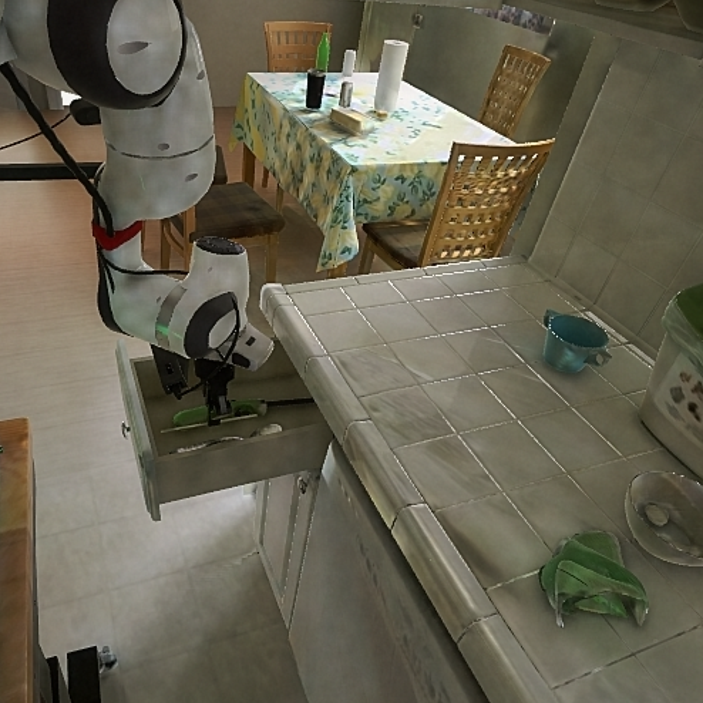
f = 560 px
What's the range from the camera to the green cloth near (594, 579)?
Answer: ~614 mm
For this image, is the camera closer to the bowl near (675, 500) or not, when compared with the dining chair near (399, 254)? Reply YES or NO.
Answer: YES
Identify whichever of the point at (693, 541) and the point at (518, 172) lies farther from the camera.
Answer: The point at (518, 172)
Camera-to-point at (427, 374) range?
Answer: ~949 mm
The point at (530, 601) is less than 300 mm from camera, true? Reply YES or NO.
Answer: NO
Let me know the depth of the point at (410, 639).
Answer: ~730 mm
